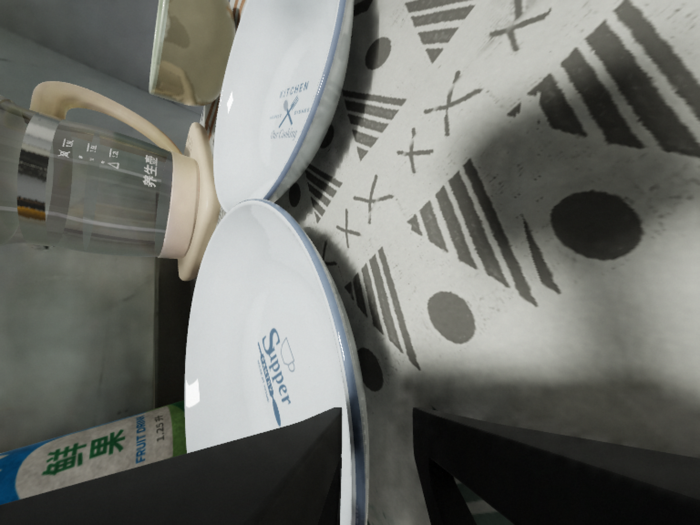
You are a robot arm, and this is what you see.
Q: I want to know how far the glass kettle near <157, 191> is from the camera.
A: That's 25.7 centimetres.
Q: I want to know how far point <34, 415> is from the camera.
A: That's 22.0 centimetres.
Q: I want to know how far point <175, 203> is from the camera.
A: That's 26.9 centimetres.
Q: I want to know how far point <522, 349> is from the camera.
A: That's 6.5 centimetres.
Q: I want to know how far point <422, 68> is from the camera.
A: That's 9.5 centimetres.
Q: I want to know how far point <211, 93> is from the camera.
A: That's 28.4 centimetres.
